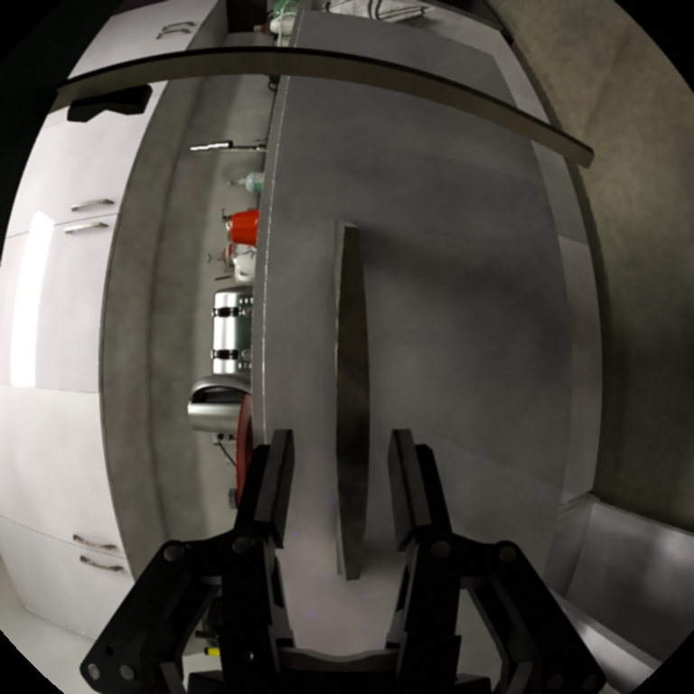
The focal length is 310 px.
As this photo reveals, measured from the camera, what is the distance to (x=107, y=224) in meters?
0.664

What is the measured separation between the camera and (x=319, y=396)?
136mm

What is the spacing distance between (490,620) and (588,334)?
773 mm

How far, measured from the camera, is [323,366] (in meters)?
0.137

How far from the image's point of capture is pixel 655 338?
0.503m

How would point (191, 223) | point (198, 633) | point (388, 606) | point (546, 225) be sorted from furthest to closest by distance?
point (191, 223)
point (198, 633)
point (546, 225)
point (388, 606)

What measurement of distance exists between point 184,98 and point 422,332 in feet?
4.992

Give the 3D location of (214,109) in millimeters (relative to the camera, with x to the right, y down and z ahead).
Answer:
(-635, -1138, 1075)

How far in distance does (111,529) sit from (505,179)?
1124 millimetres

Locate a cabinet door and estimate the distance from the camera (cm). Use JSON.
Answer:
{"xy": [55, 464], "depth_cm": 58.5}

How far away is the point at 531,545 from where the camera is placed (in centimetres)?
15.4

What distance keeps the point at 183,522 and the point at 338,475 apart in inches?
48.79

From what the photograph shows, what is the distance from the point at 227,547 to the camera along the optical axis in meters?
0.064

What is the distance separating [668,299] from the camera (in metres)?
0.458

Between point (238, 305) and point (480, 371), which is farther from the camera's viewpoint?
point (238, 305)

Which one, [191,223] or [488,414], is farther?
[191,223]

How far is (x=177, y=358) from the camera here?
1003mm

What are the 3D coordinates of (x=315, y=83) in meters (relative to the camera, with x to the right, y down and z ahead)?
(-0.020, -0.170, 0.147)
